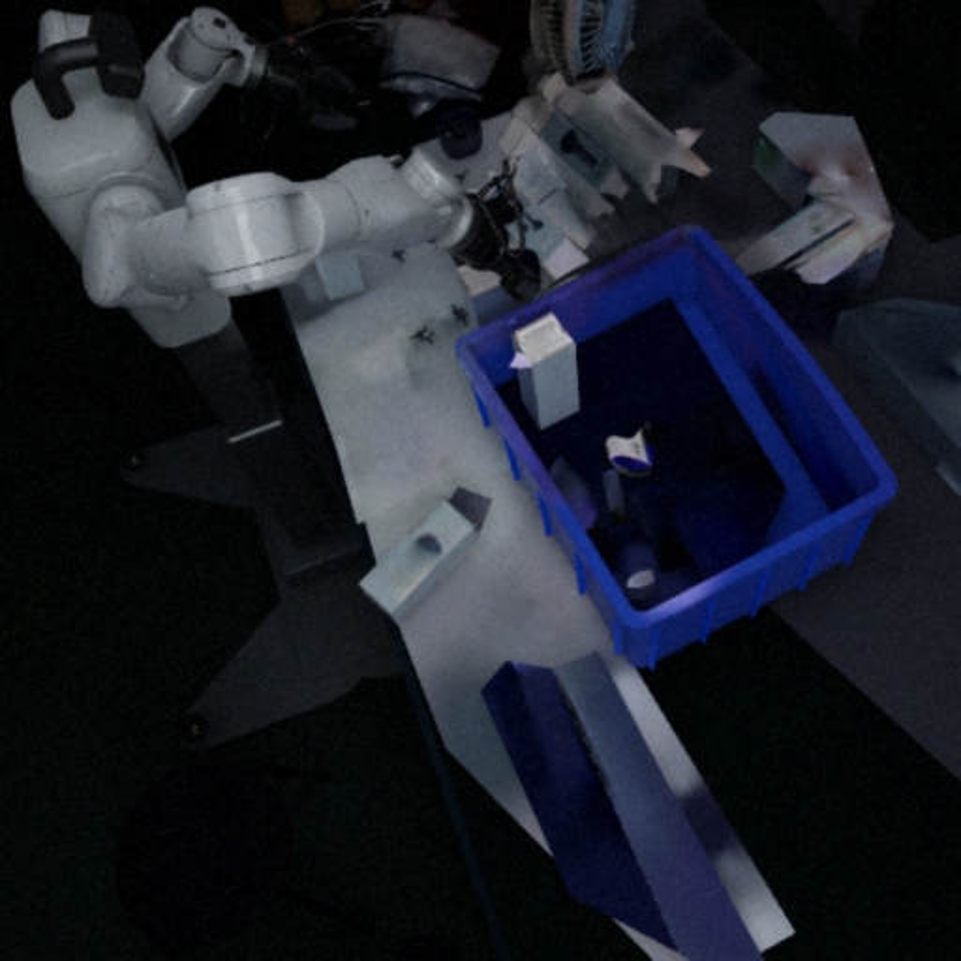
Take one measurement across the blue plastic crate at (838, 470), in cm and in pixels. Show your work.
Real span: about 57.5 cm
Opposite edges: (589, 274), (773, 598)
Span in the image = sqrt((773 - 589)^2 + (598 - 274)^2) = 373 px
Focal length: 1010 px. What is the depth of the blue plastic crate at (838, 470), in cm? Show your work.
Depth = focal length * real span / span in the image = 1010 * 57.5 / 373 = 155.7 cm
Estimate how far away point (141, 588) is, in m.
2.46
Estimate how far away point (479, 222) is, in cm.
130.3
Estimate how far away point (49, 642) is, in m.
2.42
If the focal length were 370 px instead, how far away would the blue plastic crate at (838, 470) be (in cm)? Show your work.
Depth = focal length * real span / span in the image = 370 * 57.5 / 373 = 57.0 cm
